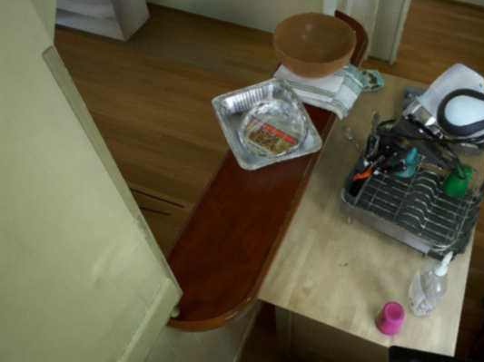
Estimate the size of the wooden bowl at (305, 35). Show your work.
True size ≈ 27.7 cm
Edge pixels: (274, 45), (355, 45)
Size in pixels = 355 - 274 = 81 px
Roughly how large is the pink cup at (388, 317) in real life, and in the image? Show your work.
True size ≈ 8.0 cm
Edge pixels: (376, 313), (403, 322)
Size in pixels = √((403 - 376)² + (322 - 313)²) = 28 px
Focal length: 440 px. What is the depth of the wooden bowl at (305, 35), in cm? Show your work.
Depth = focal length × true size / size in pixels = 440 × 27.7 / 81 = 150.5 cm
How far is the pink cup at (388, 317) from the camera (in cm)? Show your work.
Depth = focal length × true size / size in pixels = 440 × 8.0 / 28 = 125.7 cm
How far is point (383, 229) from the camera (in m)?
1.31
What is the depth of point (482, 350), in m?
1.85
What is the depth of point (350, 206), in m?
1.30
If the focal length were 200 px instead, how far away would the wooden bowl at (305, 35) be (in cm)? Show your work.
Depth = focal length × true size / size in pixels = 200 × 27.7 / 81 = 68.4 cm
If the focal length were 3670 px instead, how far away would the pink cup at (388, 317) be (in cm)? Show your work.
Depth = focal length × true size / size in pixels = 3670 × 8.0 / 28 = 1048.6 cm
